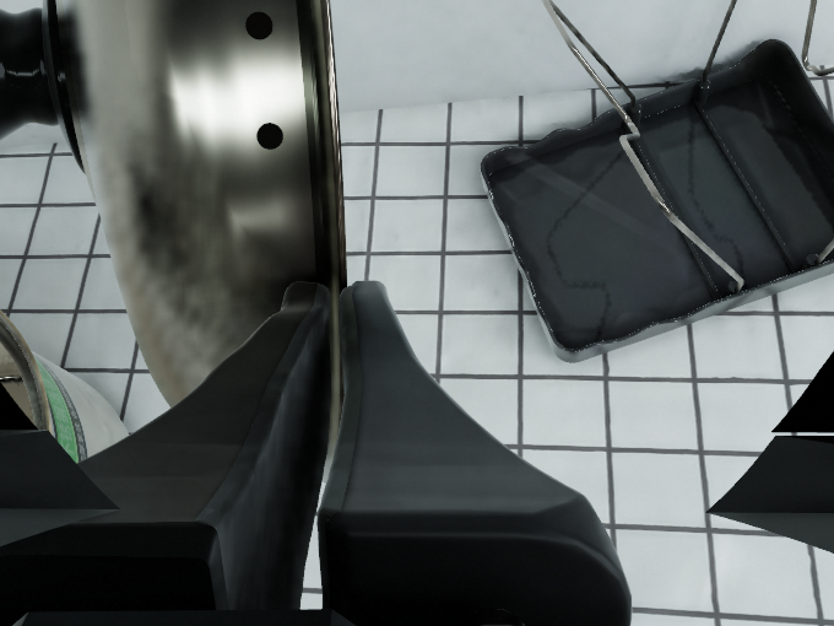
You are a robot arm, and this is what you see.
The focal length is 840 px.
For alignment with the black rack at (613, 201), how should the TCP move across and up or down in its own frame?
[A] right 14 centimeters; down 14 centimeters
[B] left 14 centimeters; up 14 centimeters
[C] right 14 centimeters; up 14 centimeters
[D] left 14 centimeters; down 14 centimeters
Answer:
A
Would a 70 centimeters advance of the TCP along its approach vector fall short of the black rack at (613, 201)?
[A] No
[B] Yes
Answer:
A
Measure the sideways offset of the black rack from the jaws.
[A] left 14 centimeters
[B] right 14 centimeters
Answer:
B
